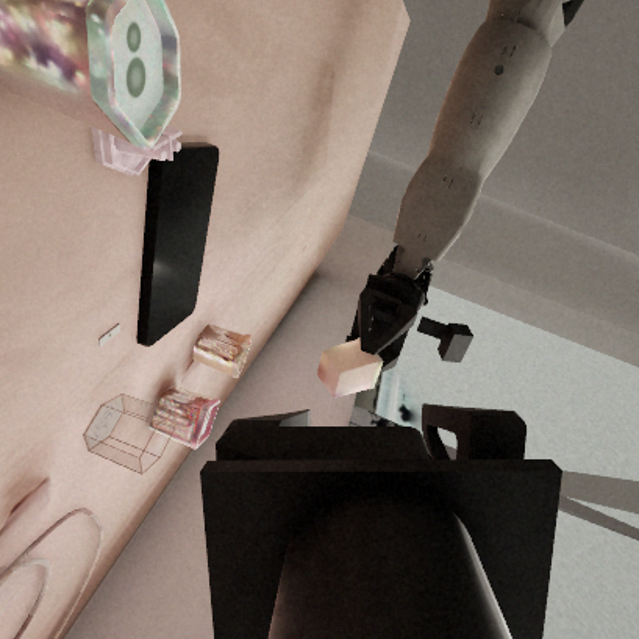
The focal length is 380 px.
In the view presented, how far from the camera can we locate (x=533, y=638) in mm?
112

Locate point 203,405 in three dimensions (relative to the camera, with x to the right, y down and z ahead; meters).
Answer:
(-0.109, 0.082, 0.374)

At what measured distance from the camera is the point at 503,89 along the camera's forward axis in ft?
1.37

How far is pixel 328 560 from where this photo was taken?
0.280 ft

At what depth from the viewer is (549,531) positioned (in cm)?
10.4

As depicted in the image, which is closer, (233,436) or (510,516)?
(510,516)

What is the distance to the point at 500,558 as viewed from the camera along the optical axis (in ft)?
0.35

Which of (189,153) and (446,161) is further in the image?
(446,161)

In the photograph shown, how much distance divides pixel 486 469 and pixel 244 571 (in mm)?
77

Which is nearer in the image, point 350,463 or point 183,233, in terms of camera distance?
point 350,463

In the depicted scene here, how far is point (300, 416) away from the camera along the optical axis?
177mm

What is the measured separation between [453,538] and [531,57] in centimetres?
51.5

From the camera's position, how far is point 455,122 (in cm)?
44.6

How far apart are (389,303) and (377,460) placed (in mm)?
314

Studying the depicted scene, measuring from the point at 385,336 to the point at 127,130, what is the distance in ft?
0.97

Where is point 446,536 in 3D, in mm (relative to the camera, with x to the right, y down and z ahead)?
(31, 53, 91)

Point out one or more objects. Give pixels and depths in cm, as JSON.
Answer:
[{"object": "smartphone", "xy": [194, 169], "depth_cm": 26.3}, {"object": "cream tapered block", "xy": [352, 364], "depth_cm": 36.0}]

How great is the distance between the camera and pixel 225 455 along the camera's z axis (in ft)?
0.42
